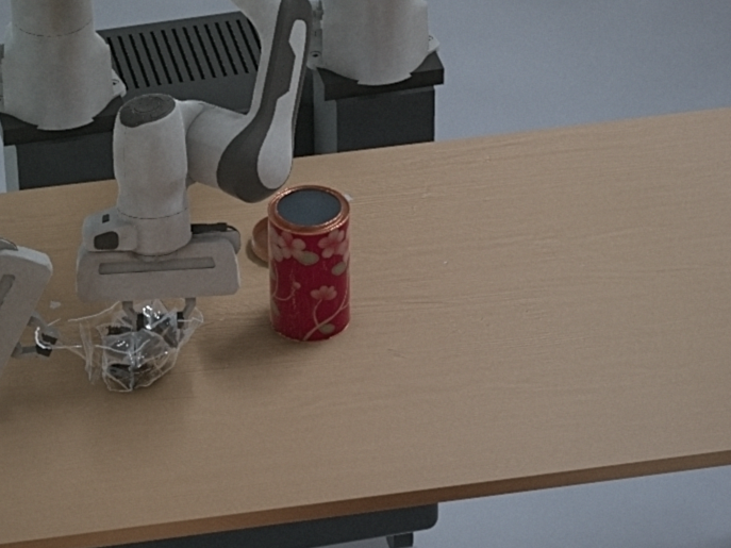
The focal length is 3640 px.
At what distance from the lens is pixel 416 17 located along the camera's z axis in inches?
196.46

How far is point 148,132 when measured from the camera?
4341mm

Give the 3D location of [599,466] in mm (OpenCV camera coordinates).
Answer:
(281, 231, 4376)

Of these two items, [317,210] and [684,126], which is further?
[684,126]

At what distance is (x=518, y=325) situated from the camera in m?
4.60

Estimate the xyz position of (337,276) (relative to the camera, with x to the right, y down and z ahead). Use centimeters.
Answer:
(-3.4, 0.3, 452.3)

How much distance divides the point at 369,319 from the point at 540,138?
0.46m

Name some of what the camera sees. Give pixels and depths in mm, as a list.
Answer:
- clear bag [137,353]: 4442 mm

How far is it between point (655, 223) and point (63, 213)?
77.7 centimetres

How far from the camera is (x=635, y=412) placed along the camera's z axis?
445.8cm

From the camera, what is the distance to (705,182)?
4.84m

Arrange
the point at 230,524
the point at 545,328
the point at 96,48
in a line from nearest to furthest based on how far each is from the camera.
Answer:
1. the point at 230,524
2. the point at 545,328
3. the point at 96,48

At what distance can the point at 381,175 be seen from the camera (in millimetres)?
4856

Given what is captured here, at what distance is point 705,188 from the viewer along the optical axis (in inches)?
190.17

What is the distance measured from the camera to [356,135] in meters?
5.03

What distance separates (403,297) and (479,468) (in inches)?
13.75

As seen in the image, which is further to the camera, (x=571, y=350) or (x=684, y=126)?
(x=684, y=126)

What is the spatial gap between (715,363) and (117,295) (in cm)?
74.8
